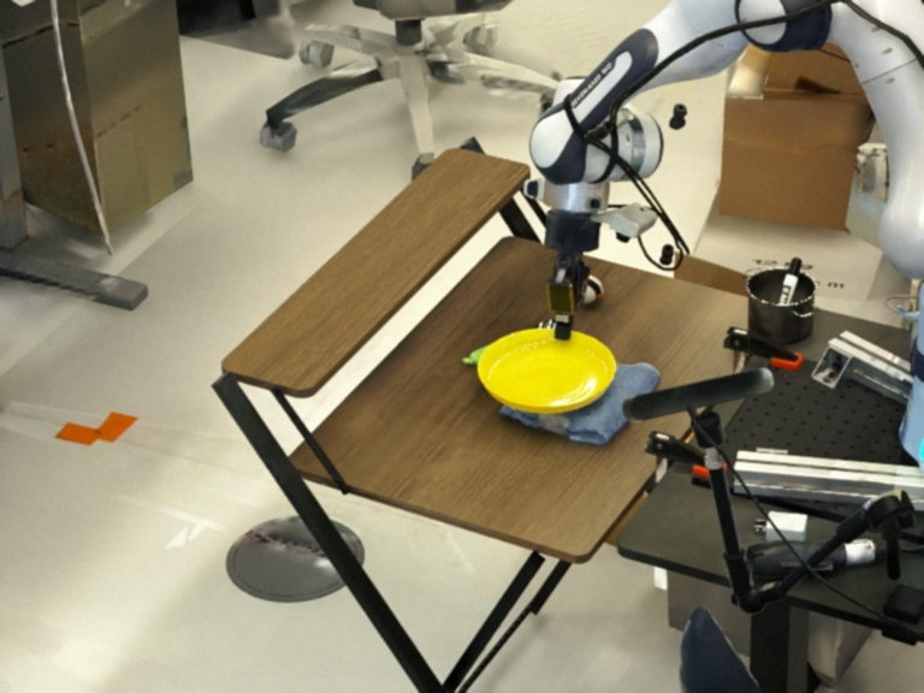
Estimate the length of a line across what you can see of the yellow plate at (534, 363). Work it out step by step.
Real size: about 18.4 cm
Opposite edges: (477, 371), (615, 371)
Size in the image = 615 - 477 = 138 px
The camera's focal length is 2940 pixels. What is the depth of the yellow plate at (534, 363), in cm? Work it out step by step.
Depth = focal length * real size / size in the image = 2940 * 18.4 / 138 = 392.0 cm
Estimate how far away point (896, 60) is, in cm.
346.4
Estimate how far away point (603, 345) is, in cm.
395.0
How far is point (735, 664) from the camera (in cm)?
283.0
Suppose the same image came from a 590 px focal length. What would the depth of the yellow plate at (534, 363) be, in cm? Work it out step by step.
Depth = focal length * real size / size in the image = 590 * 18.4 / 138 = 78.7 cm
